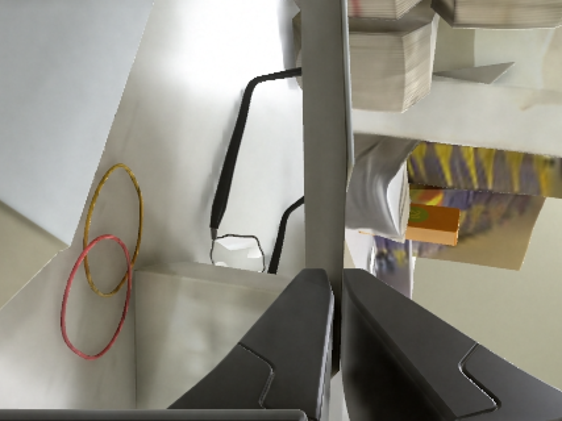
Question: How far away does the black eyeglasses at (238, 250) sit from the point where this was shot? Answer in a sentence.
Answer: The black eyeglasses at (238, 250) appears at a camera distance of 39.9 cm.

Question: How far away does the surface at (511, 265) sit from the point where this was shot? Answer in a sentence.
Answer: The surface at (511, 265) appears at a camera distance of 119.0 cm.

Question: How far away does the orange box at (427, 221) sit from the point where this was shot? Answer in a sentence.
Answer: The orange box at (427, 221) appears at a camera distance of 87.6 cm.

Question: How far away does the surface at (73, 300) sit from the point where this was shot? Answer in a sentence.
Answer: The surface at (73, 300) appears at a camera distance of 26.6 cm.

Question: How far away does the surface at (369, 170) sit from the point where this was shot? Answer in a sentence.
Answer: The surface at (369, 170) appears at a camera distance of 68.9 cm.

